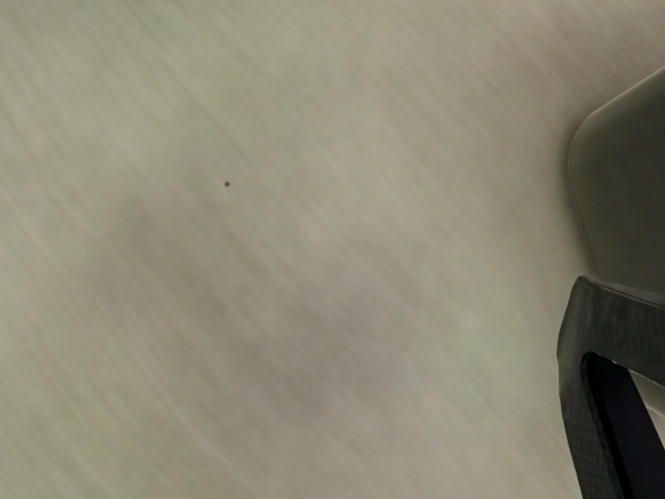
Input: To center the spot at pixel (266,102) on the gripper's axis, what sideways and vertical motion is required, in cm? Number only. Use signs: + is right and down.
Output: (-0.1, 1.4)
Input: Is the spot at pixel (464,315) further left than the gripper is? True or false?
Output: False
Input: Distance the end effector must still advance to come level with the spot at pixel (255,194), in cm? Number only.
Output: 18.4
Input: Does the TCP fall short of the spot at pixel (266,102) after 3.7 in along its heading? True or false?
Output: True
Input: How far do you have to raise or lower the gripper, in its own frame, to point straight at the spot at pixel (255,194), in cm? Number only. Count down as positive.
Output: 5.5
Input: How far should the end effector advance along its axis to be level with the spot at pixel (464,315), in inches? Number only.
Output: 6.1
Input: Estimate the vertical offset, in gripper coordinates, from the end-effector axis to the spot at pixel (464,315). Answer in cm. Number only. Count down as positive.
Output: 10.7
